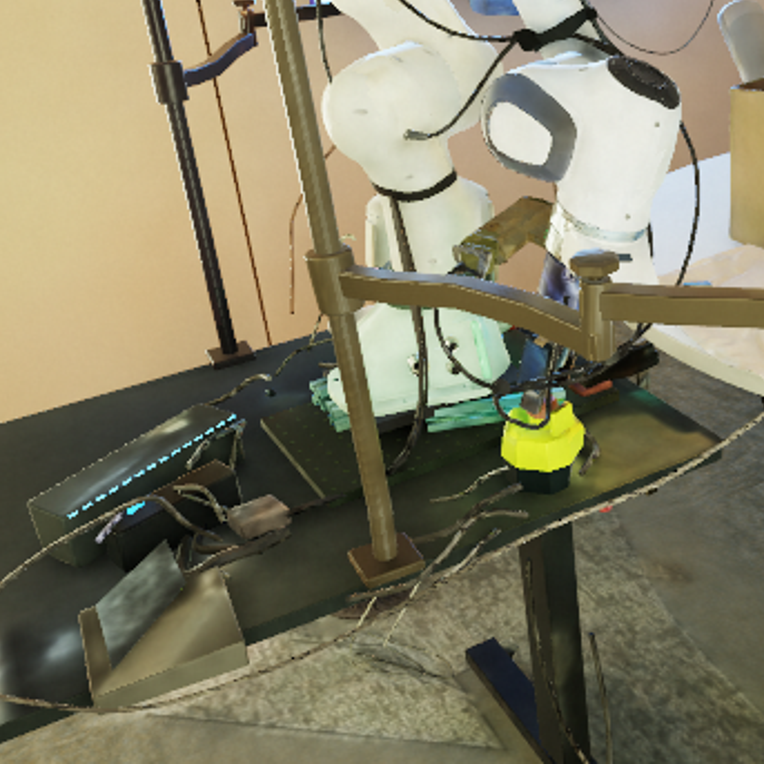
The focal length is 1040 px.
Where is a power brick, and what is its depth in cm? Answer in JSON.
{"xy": [252, 513], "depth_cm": 107.0}
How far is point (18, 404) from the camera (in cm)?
258.1
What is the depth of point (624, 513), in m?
2.313
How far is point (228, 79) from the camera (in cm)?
251.6
